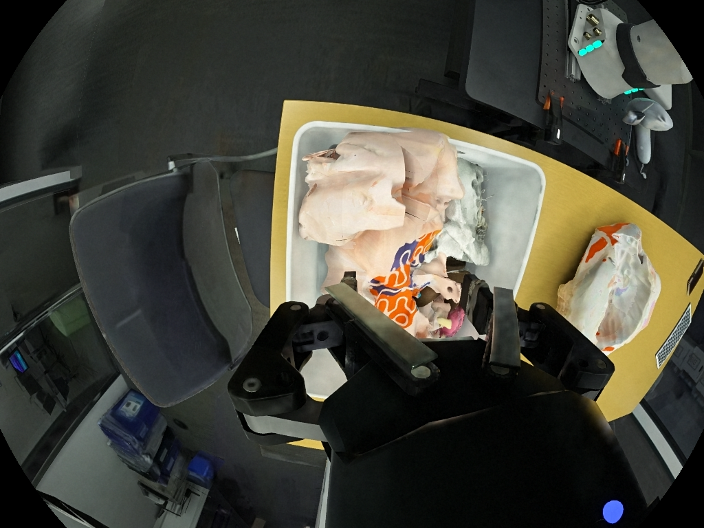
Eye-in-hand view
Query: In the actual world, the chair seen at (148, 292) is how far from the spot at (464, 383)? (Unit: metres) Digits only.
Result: 0.573
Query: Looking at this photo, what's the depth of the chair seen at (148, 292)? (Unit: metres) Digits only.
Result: 0.431
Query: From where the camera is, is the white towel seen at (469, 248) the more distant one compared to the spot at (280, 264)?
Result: no
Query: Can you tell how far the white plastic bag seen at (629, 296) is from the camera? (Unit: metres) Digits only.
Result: 0.389
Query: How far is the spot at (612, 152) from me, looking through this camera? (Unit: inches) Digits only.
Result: 14.3
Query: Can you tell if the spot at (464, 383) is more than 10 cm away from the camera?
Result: no
